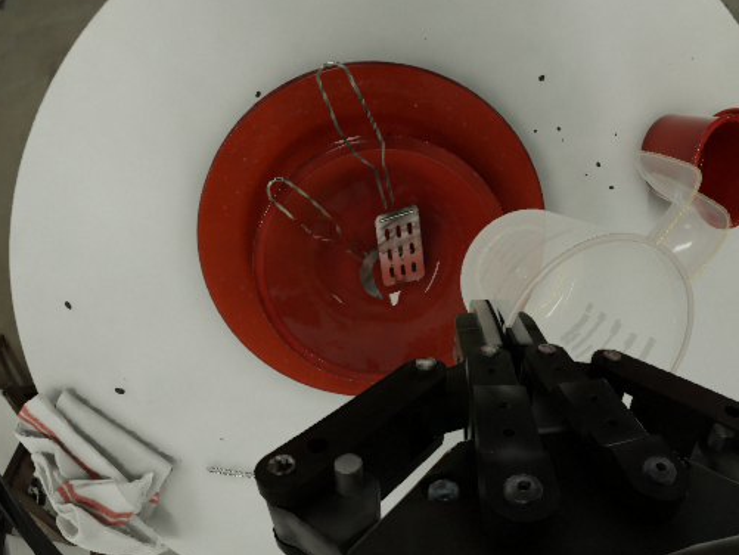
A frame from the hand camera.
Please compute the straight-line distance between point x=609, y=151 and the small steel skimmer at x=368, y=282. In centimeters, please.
22.9 cm
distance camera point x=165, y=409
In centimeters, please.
40.9 cm
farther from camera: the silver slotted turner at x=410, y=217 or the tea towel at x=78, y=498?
the tea towel
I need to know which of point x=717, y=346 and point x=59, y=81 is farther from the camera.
point x=717, y=346
